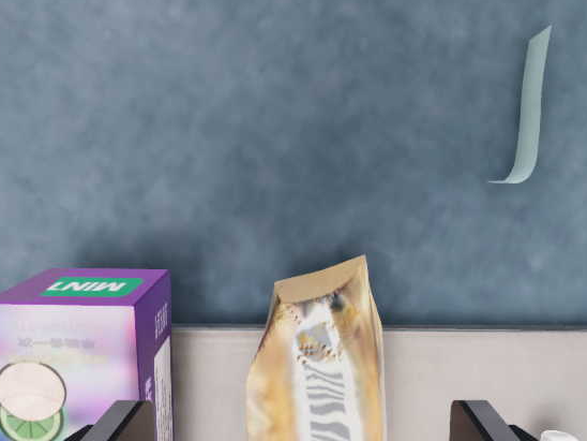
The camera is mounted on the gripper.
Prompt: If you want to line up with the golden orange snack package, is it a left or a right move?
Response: right

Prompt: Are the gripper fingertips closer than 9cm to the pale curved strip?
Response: no

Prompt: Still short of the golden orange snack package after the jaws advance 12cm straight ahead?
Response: no

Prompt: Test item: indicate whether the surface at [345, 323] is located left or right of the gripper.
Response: right

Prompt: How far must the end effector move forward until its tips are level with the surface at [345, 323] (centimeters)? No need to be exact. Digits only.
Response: 6

